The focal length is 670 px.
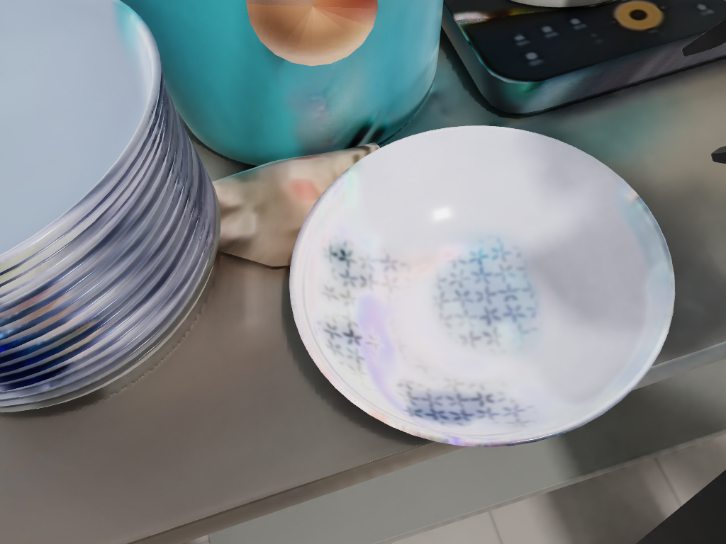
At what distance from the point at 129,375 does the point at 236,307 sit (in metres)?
0.092

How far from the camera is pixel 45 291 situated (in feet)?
1.114

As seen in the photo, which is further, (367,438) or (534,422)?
(367,438)

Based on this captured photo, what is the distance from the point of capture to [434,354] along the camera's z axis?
46.2 centimetres

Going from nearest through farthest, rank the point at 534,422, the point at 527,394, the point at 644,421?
1. the point at 534,422
2. the point at 527,394
3. the point at 644,421

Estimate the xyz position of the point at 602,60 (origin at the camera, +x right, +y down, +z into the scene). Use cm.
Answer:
(19.7, -17.4, 54.7)

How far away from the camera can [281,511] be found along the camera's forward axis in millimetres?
967

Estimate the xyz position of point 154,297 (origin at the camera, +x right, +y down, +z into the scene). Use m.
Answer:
(-0.127, 0.015, 0.406)

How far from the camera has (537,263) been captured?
0.490m

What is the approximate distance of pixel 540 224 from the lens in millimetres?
496

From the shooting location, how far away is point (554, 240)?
1.604 feet

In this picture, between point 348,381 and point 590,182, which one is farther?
point 590,182

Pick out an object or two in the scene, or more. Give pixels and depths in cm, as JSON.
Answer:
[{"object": "ribbed container", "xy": [125, 180], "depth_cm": 33.7}]

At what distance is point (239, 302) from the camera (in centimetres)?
51.5

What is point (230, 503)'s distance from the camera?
1.417 feet

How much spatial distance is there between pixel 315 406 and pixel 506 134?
242 millimetres

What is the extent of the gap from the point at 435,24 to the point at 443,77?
0.284 ft

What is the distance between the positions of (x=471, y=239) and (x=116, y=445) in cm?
29.7
